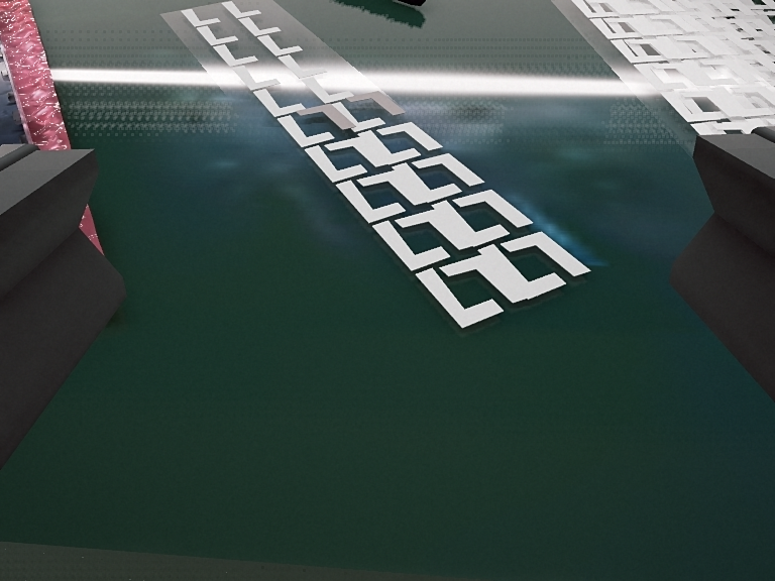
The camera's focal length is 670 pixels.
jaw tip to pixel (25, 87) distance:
250 millimetres
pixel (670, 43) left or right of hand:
right
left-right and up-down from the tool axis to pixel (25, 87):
left: 153 millimetres, down: 19 millimetres
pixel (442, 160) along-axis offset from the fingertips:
137 millimetres
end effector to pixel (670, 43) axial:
229 millimetres
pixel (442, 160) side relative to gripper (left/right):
right
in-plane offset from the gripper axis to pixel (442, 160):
right: 21 millimetres, down: 35 millimetres
